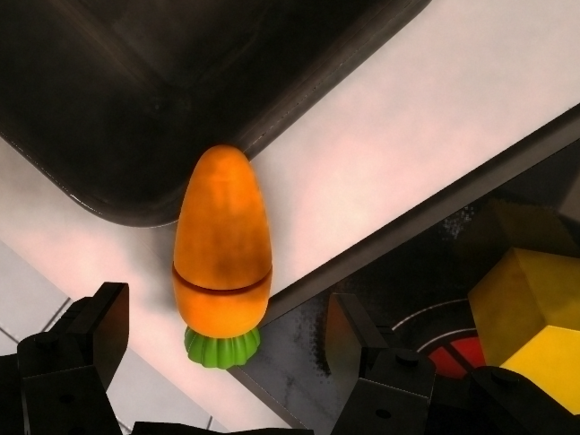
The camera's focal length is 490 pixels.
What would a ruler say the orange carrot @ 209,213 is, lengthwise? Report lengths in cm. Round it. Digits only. 5
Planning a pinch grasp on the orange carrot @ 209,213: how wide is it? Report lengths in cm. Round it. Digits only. 3
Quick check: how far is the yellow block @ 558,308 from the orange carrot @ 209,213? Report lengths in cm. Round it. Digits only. 11
